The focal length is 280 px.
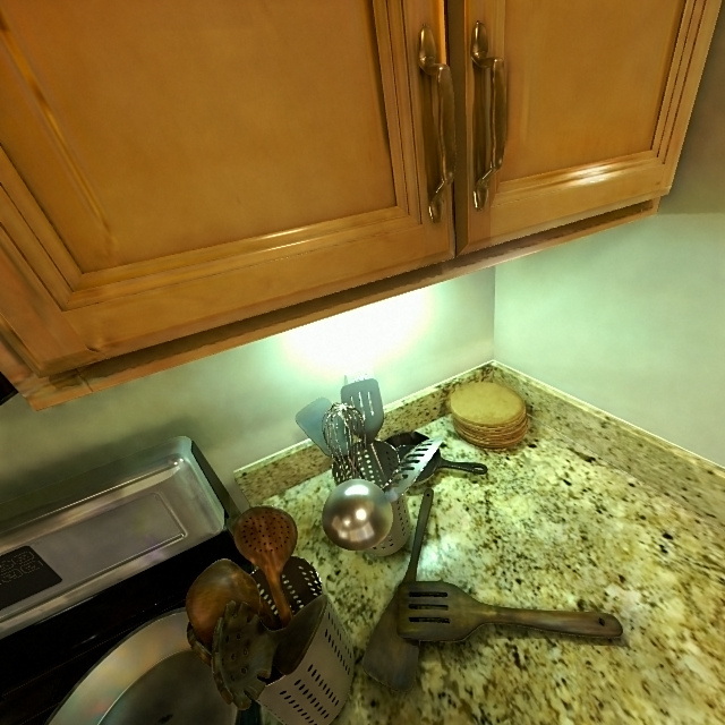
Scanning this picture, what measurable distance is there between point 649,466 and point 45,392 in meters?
0.851

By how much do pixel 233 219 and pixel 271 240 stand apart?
2.9cm

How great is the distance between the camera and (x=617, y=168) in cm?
32.6

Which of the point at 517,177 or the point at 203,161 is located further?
the point at 517,177

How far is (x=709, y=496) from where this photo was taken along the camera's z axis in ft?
1.495

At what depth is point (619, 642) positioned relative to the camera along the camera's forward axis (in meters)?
0.372

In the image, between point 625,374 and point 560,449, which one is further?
point 560,449

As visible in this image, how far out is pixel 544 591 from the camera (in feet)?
1.416

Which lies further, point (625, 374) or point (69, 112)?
point (625, 374)

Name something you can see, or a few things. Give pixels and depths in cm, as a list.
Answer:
- perforated wooden spoon (264,528): 36.9 cm
- brown wooden spatula (387,653): 39.5 cm
- silver ladle (348,528): 33.1 cm
- slotted turner (374,389): 51.7 cm
- slotted wooden utensil (463,619): 40.4 cm

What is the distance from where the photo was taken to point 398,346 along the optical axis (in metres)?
0.696

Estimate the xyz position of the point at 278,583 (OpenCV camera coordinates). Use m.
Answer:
(-0.109, 0.286, 0.362)

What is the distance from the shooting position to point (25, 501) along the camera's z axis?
0.412 metres

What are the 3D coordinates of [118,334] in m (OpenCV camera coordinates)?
(-0.171, -0.019, 0.197)

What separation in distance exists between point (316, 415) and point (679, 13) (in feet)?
2.202

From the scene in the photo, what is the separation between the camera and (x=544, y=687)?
13.84 inches

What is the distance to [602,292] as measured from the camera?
1.700ft

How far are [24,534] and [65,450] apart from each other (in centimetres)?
15.9
